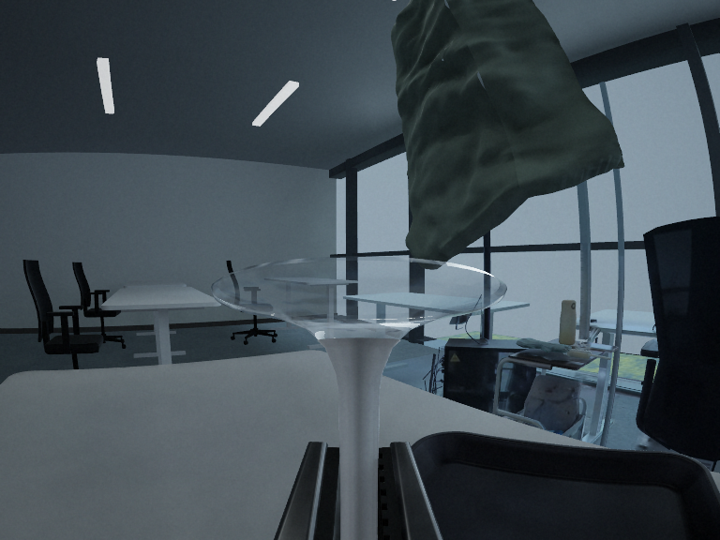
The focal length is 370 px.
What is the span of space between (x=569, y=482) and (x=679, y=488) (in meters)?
0.114

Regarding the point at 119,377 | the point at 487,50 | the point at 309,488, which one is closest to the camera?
the point at 309,488

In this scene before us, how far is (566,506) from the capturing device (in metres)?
0.239

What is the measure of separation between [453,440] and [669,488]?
0.237 meters

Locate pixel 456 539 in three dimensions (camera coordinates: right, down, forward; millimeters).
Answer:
(72, 203, 224)

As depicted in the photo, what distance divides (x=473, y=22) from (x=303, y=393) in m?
0.552

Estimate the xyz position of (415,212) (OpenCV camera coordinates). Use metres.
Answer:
(0.044, -0.046, 0.290)

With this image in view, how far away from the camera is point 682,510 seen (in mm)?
181

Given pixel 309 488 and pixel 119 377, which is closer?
pixel 309 488

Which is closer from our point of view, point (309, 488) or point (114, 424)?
point (309, 488)

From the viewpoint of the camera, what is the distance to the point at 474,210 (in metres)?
0.205

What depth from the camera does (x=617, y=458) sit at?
0.267 metres

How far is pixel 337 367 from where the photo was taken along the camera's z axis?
0.259 feet

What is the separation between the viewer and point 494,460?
1.080 ft

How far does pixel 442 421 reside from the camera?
1.514ft

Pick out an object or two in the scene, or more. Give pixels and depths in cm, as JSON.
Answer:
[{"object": "green cloth", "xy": [527, 70], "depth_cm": 18.5}, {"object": "clear wine glass", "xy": [426, 292], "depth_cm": 6.2}]

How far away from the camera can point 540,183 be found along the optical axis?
0.550ft

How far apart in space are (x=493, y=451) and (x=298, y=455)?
20.9 cm
